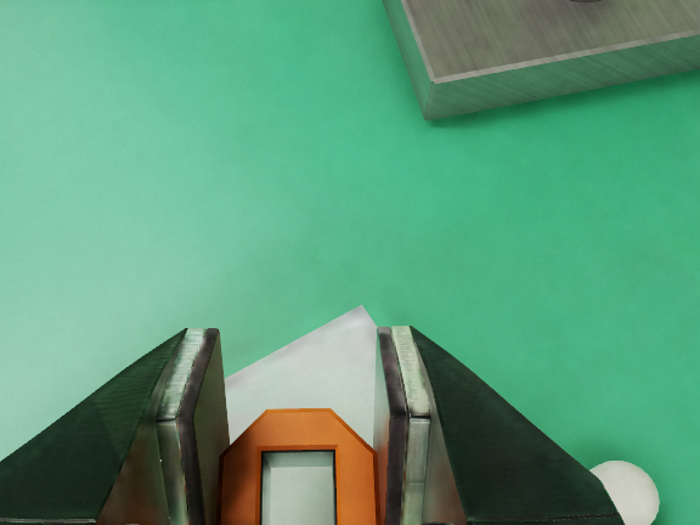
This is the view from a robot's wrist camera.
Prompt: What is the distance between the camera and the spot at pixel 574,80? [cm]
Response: About 18.2 cm from the camera.

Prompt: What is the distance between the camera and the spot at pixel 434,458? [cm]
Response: About 8.4 cm from the camera.

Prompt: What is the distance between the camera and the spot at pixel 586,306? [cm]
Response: About 16.3 cm from the camera.

